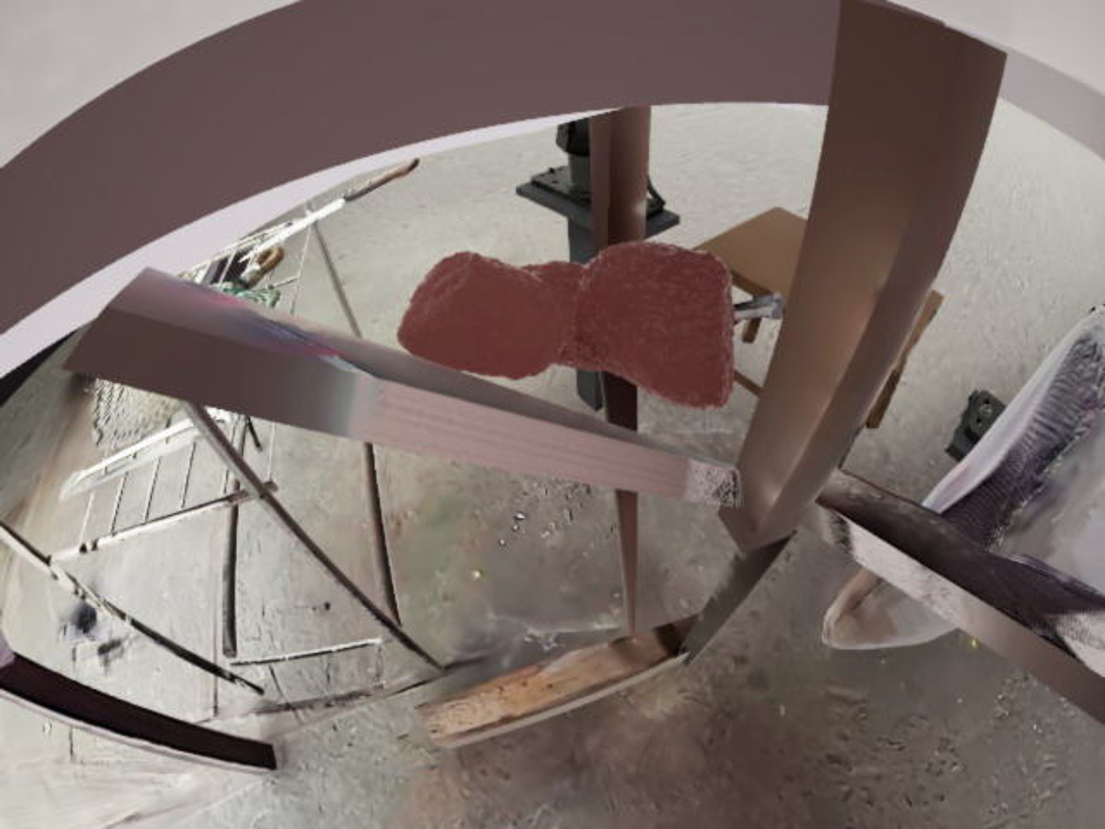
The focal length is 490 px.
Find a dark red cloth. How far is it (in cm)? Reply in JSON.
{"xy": [662, 297], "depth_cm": 15.9}
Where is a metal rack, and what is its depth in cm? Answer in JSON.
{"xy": [235, 463], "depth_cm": 27.1}
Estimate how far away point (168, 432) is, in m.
0.341
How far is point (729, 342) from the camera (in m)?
0.169
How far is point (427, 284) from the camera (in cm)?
16.8
